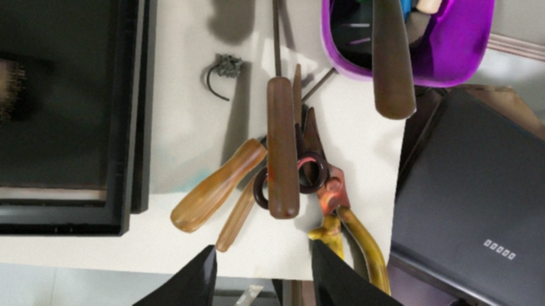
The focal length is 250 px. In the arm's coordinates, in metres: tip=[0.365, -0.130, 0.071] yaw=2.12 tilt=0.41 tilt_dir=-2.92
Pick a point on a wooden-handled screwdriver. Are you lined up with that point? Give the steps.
Wooden-handled screwdriver: at (238, 216)
Spot straight below the gripper: (248, 204)
Error right in the image ≈ -0.008 m
Error up in the image ≈ -0.011 m
Image right, in the arm's axes = (cos(yaw), sin(yaw)) = (cos(2.12), sin(2.12)) = (-0.522, 0.853)
Image up, in the arm's axes = (-sin(yaw), cos(yaw)) = (-0.853, -0.522)
Move = error right · image right + error up · image up = -0.008 · (-0.522, 0.853) + (-0.011) · (-0.853, -0.522) = (0.014, -0.001) m
Goal = tip + move = (0.365, -0.130) + (0.014, -0.001) = (0.379, -0.131) m
Length of the move = √(0.014² + (-0.001)²) = 0.014 m
Lined up (within 0.02 m)? 0.014 < 0.02, so yes
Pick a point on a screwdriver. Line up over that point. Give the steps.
Screwdriver: at (281, 104)
Spot straight below the gripper: (248, 204)
Error right in the image ≈ 0.025 m
Error up in the image ≈ 0.088 m
Image right, in the arm's axes = (cos(yaw), sin(yaw)) = (cos(2.12), sin(2.12)) = (-0.522, 0.853)
Image up, in the arm's axes = (-sin(yaw), cos(yaw)) = (-0.853, -0.522)
Move = error right · image right + error up · image up = 0.025 · (-0.522, 0.853) + 0.088 · (-0.853, -0.522) = (-0.088, -0.025) m
Goal = tip + move = (0.365, -0.130) + (-0.088, -0.025) = (0.277, -0.155) m
Length of the move = √((-0.088)² + (-0.025)²) = 0.091 m
Lined up before the move (within 0.02 m)? 0.091 ≥ 0.02, so no
